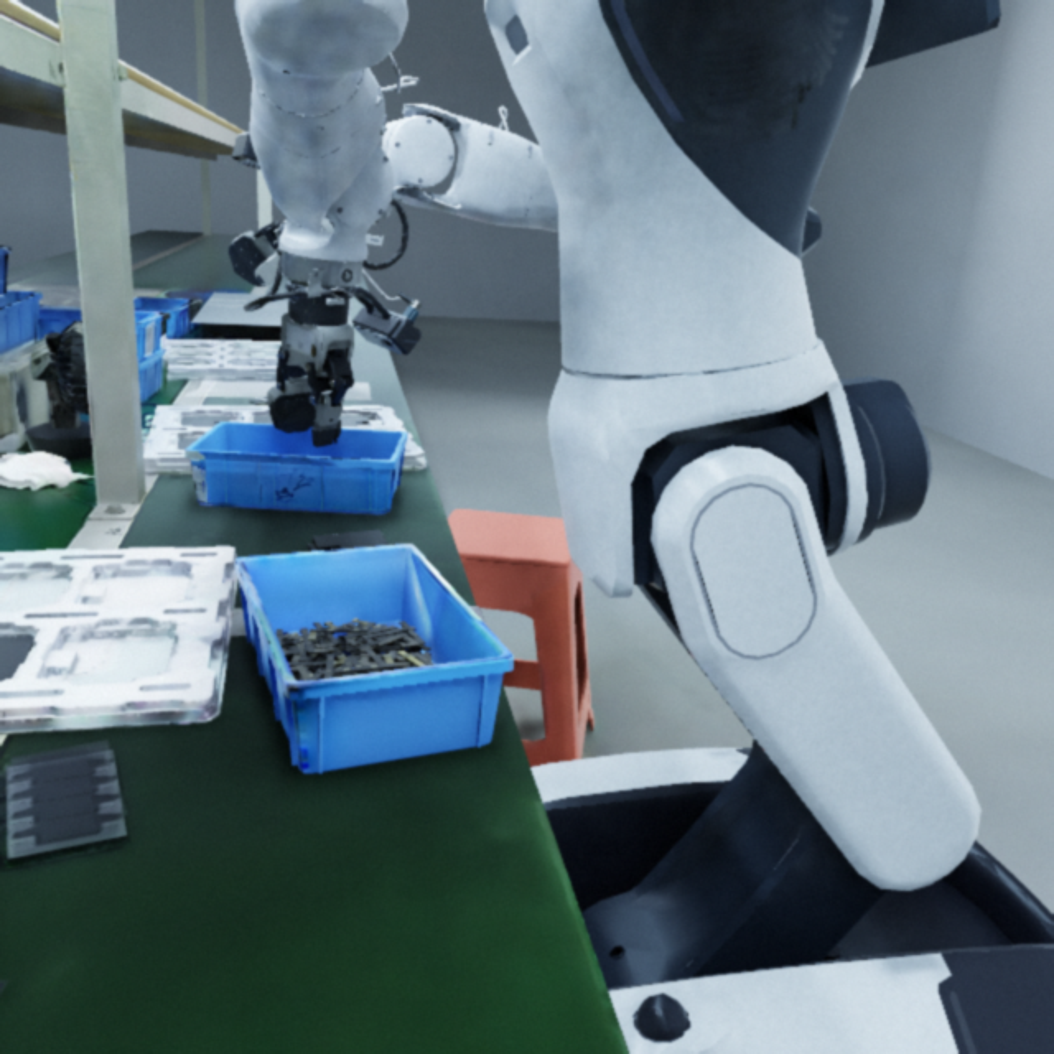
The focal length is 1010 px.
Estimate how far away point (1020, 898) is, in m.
1.195
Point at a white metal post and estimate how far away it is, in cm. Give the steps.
Position in the image: (102, 121)
Edge pixels: (77, 261), (131, 257)
Apparent span = sqrt((131 - 77)^2 + (261 - 257)^2) = 54 px
Real span: about 4.8 cm
Distance = focal length * real span / apparent span = 1010 * 4.8 / 54 = 89.8 cm
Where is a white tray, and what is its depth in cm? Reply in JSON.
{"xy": [124, 606], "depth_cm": 76.7}
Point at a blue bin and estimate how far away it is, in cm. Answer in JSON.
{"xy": [440, 715], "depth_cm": 58.8}
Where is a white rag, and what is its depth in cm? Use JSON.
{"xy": [22, 478], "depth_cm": 104.9}
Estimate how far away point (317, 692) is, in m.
0.546
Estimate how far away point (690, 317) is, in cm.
77.7
